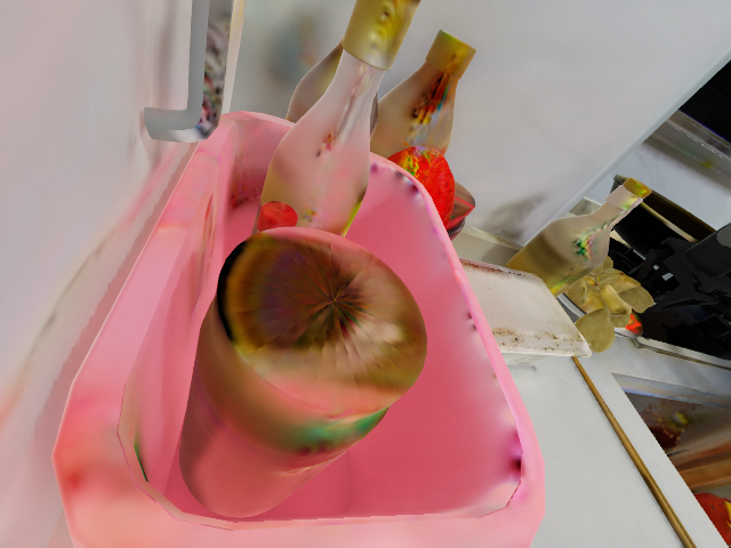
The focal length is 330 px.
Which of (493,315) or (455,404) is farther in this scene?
(493,315)

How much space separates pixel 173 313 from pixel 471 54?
30.9 centimetres

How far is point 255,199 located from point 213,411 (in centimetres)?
20.8

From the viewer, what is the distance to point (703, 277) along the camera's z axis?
1.690 feet

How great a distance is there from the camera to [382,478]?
0.213 m

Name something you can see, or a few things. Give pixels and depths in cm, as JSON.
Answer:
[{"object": "jar", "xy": [360, 340], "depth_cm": 11.5}, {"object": "yellow-beige curved food", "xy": [610, 274], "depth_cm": 58.1}, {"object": "bottle", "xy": [551, 248], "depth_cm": 46.0}]

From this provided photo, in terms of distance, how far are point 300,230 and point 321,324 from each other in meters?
0.049

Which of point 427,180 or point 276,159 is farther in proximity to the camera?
point 427,180

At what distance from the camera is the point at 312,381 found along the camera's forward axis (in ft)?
0.316

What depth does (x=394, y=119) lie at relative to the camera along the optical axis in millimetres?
306

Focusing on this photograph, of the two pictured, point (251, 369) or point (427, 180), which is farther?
point (427, 180)

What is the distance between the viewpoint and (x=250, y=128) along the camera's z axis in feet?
0.777

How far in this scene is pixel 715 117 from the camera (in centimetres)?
81.8

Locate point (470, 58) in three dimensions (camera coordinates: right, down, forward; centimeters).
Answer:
(9.0, -18.8, 29.0)

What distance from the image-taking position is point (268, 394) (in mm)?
94

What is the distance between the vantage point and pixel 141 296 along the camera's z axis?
0.110 metres

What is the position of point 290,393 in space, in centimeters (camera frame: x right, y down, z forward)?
(-2.1, 3.4, 9.1)

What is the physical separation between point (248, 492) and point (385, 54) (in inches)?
8.76
